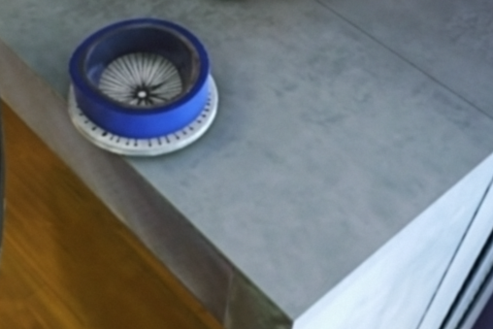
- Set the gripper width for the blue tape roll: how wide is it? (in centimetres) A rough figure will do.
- The true width of the blue tape roll is 9 centimetres.
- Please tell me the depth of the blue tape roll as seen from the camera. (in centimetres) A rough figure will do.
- The image puts the blue tape roll at a depth of 57 centimetres.
